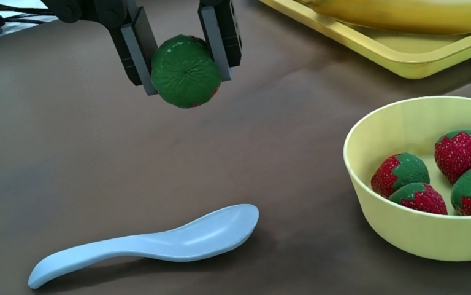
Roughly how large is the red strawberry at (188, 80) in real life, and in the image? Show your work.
Actual size ~ 3.3 cm
Edge pixels: (168, 40), (200, 105)
Size in pixels = sqrt((200 - 168)**2 + (105 - 40)**2) = 72 px
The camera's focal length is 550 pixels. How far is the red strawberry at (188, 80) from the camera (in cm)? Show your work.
Depth = focal length * actual size / size in pixels = 550 * 3.3 / 72 = 25.2 cm
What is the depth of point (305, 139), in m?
0.432
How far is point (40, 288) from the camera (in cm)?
34.5
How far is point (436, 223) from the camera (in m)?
0.283
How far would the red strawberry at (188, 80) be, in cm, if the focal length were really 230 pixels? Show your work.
Depth = focal length * actual size / size in pixels = 230 * 3.3 / 72 = 10.5 cm
